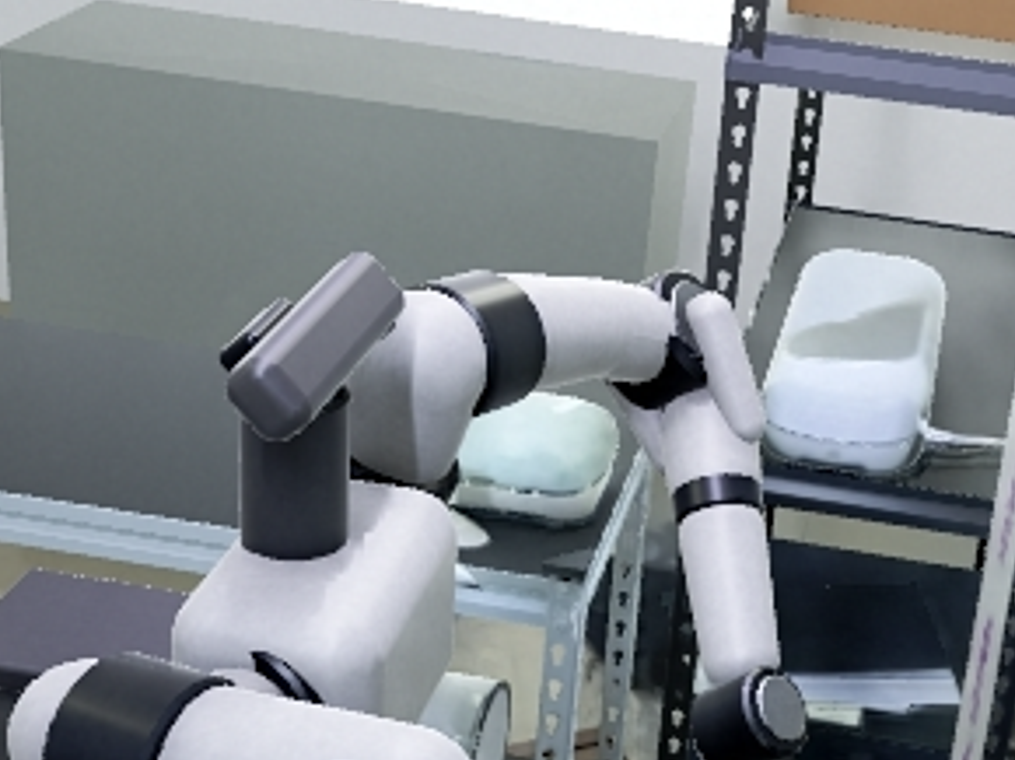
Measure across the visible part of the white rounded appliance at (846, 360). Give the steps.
Physical size ≈ 18.2 cm
Opposite edges: (773, 350), (933, 373)
Size in the image = √((933 − 773)² + (373 − 350)²) = 162 px
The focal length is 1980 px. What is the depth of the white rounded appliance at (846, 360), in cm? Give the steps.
Distance = focal length × physical size ÷ size in the image = 1980 × 18.2 ÷ 162 = 222.4 cm
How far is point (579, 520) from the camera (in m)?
1.892
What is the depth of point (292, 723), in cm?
96.2
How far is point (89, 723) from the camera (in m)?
0.970
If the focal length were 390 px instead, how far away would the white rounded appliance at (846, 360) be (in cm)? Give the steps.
Distance = focal length × physical size ÷ size in the image = 390 × 18.2 ÷ 162 = 43.8 cm
